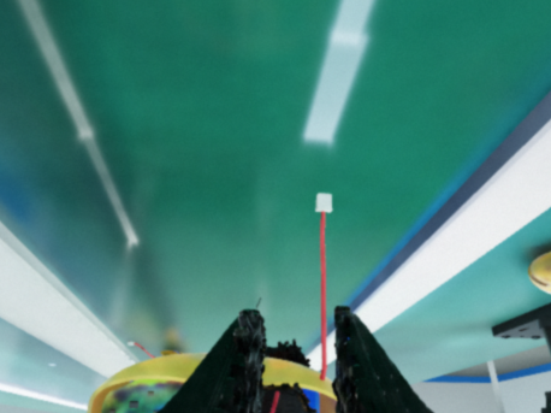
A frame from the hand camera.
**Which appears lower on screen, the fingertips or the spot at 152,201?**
In the image, the fingertips appear lower than the spot at 152,201.

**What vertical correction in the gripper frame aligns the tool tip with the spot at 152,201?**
It's 5.4 cm down in the gripper's frame.

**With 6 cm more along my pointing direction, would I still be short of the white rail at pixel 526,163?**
yep

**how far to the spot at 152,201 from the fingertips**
About 18.7 cm.

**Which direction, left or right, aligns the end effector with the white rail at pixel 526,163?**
Right, judging by the image.

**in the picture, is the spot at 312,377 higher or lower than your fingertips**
The spot at 312,377 is lower in the picture.

